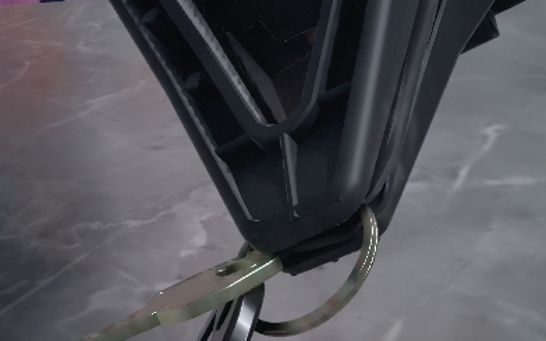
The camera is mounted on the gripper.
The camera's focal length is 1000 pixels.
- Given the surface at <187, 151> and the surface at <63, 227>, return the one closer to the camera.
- The surface at <63, 227>.
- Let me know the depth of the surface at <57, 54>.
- 18.0 inches.
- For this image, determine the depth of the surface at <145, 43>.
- 5.5 inches.
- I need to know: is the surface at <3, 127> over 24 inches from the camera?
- No.
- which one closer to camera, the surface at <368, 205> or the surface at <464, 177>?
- The surface at <368, 205>.
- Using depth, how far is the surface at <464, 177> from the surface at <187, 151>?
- 3.9 inches.
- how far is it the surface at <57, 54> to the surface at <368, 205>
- 14.4 inches.
